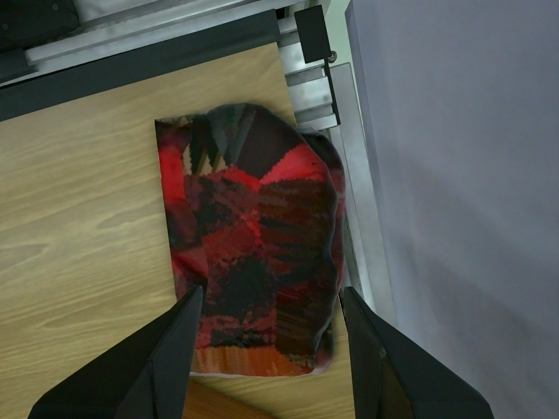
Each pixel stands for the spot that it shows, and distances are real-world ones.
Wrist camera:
(1) The point at (389, 375) to the point at (366, 364), how far? Tell me briefly.
Solution: Around 23 millimetres.
(2) The point at (302, 306) and the point at (253, 106): distance? Tell me briefly.
Solution: Looks like 170 millimetres.
(3) what depth is the point at (253, 106) at
Tell me briefly.
Solution: Close to 222 millimetres.
(4) What's the distance from my viewpoint to the point at (389, 375)? Tell me briefly.
Solution: Somewhere near 92 millimetres.
(5) For the point at (233, 192) and the point at (366, 364), whose distance to the camera is larger? Tell me briefly.
Solution: The point at (233, 192) is further.
(6) From this vantage point, how far off is the point at (302, 306)? Tell me briefly.
Solution: 260 millimetres or so.
(7) How far off is the point at (322, 223) from the point at (31, 130)? Tell me briefly.
Solution: I get 244 millimetres.
(8) How far back from the lens is the point at (31, 130)? Tell me briefly.
Solution: Roughly 238 millimetres.
